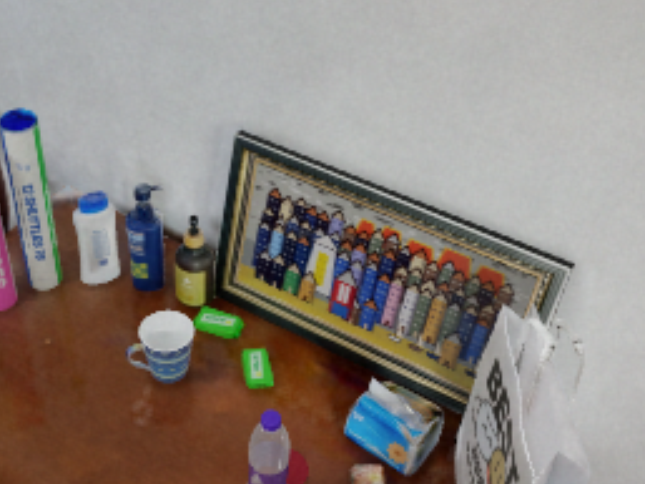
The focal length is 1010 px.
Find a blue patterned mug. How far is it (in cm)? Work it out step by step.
Position in the image: (174, 344)
Opposite edges: (150, 372), (182, 313)
Size in the image = √((182 - 150)² + (372 - 313)²) = 67 px
Real size ≈ 11.8 cm
Distance from the camera = focal length × real size / size in the image = 1010 × 11.8 / 67 = 177.9 cm
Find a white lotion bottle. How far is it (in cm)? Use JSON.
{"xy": [94, 226], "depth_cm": 188.0}
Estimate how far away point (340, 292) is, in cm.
181.2
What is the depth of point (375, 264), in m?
1.747
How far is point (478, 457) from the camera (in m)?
1.564
